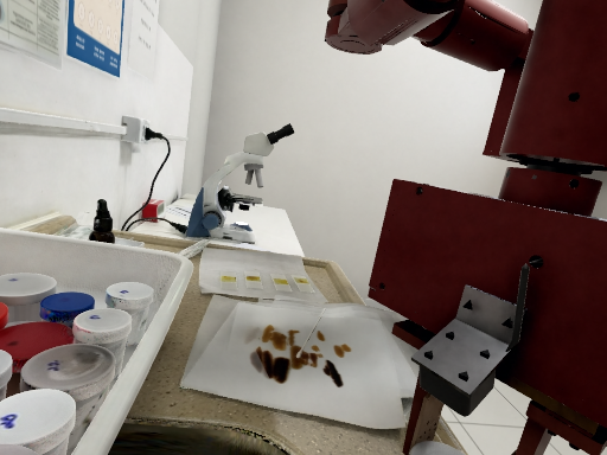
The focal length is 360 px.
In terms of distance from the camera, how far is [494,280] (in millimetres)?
163

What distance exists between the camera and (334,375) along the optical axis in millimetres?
369

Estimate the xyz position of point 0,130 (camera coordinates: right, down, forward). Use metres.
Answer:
(-0.410, -0.131, 0.489)

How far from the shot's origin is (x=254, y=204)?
1093 millimetres

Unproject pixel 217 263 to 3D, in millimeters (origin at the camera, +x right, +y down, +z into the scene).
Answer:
(-153, 64, 642)

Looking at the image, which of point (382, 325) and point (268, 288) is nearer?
point (382, 325)

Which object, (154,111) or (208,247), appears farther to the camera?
(154,111)

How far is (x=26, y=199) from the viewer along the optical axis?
0.57m

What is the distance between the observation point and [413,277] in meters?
0.20

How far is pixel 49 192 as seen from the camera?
2.056 ft

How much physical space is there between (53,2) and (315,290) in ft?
2.02

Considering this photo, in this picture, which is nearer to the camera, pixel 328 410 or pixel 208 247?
pixel 328 410

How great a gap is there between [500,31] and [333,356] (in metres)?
0.44

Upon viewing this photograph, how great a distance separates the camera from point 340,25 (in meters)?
0.37

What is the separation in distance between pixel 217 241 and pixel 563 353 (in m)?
1.03

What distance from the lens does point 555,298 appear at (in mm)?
145

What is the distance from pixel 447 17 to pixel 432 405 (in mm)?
413

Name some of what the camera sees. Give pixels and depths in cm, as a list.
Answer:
- microscope (203, 225): 109.2 cm
- white paper sheet (272, 260): 69.9 cm
